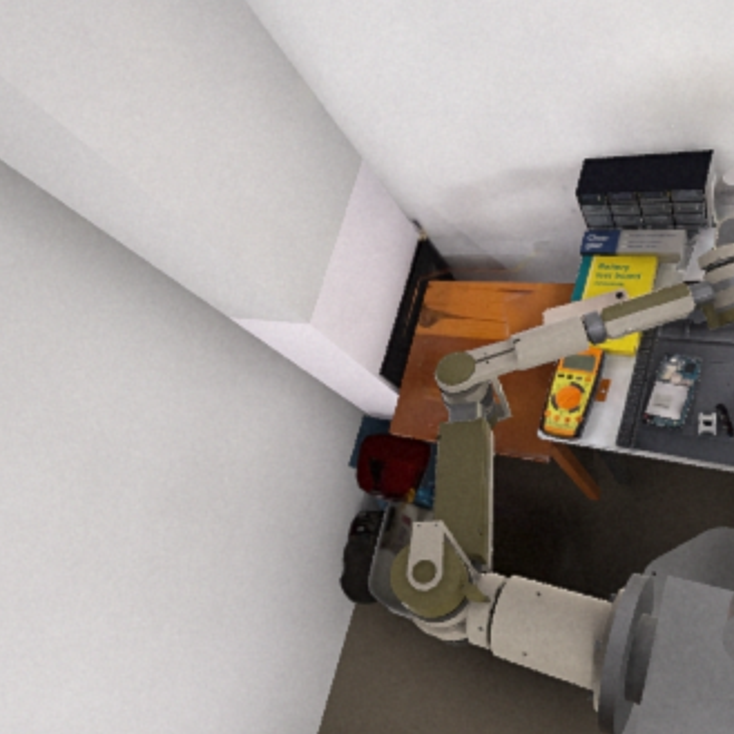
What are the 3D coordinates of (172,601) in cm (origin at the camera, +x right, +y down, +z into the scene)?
(-45.7, 55.0, 150.6)

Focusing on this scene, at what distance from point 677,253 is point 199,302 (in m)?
0.973

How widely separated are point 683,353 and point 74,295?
1.128 m

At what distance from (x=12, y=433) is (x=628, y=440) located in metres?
1.110

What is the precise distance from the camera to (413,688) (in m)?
2.026

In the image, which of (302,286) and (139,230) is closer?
(139,230)

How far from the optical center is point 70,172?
107.4 centimetres

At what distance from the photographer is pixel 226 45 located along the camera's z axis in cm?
118.4

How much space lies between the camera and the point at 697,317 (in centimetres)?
128.1

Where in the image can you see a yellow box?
(596, 277)

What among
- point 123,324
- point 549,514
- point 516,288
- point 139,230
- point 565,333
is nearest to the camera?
point 565,333

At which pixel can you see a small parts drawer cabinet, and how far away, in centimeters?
[657,186], 126.6 centimeters

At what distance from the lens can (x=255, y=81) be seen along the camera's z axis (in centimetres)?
125.2

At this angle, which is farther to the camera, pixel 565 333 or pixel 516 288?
pixel 516 288

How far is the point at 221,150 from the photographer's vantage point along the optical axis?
119.5cm

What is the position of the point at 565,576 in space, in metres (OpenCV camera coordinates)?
(0.577, 0.621, 1.960)

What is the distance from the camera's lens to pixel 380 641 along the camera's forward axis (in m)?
2.132

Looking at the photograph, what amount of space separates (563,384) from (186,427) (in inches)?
32.01

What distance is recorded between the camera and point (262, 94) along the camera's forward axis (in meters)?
1.270
